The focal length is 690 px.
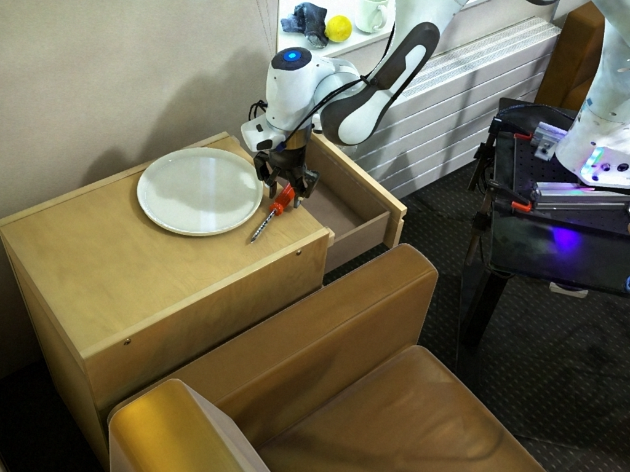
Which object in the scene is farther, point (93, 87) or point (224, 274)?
point (93, 87)

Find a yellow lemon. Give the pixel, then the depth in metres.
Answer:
(337, 31), 1.805 metres

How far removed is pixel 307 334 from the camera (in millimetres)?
1289

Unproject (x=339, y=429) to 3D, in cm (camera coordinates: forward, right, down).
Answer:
(141.9, 5.2, 40.1)

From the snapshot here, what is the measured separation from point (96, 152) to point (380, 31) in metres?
0.856

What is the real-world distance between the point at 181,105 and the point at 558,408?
1371mm

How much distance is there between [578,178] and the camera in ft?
4.976

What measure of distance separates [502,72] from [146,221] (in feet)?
4.489

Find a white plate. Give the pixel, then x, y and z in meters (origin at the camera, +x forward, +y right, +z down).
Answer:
(210,198), at (1.452, -0.221, -0.079)

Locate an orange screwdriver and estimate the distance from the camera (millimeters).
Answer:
(279, 204), 1426 millimeters

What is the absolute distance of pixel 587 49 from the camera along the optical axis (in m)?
2.269

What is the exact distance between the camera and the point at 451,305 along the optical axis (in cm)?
223.9

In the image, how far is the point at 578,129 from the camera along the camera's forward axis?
1.458m

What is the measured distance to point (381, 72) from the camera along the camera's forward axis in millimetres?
1137

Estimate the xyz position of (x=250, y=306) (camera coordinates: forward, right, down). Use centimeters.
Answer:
(140.6, -13.2, 14.4)

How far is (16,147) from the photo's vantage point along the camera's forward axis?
1.406 metres

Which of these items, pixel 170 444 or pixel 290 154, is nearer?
pixel 170 444

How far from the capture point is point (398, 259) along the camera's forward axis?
4.692 feet

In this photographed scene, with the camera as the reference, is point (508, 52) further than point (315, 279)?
Yes

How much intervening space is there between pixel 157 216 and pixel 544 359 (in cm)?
132.8
